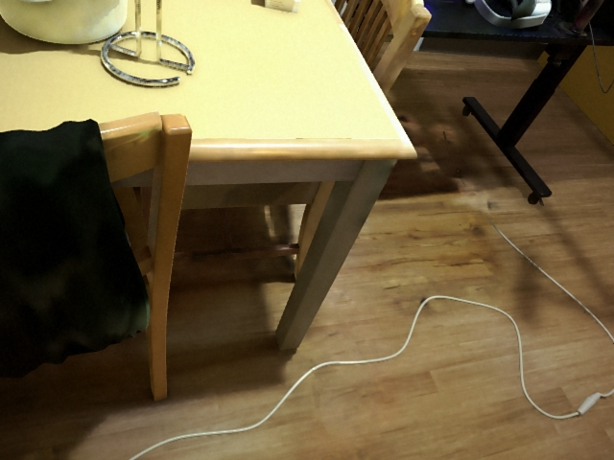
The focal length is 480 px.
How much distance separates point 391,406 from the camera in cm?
131.4

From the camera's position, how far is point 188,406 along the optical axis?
3.906ft

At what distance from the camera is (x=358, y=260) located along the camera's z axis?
5.290 ft

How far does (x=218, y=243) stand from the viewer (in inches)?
59.87

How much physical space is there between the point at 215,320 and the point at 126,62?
80.4 cm

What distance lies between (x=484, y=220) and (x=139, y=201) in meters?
1.27

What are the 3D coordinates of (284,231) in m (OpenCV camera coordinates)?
(-0.075, 0.005, 1.616)

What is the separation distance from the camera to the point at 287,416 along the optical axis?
123.2 cm

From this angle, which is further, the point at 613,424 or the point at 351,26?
the point at 613,424

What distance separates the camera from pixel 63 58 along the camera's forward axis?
2.294ft

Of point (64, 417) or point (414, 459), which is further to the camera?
point (414, 459)

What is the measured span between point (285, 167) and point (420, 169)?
4.466 feet

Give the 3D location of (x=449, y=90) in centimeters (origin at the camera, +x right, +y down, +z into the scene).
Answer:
(72.2, -70.7, 245.7)

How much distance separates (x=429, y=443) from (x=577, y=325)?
75.1 cm

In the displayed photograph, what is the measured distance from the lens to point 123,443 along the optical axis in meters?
1.11

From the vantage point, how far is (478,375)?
144.1cm

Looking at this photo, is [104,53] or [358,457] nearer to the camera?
[104,53]
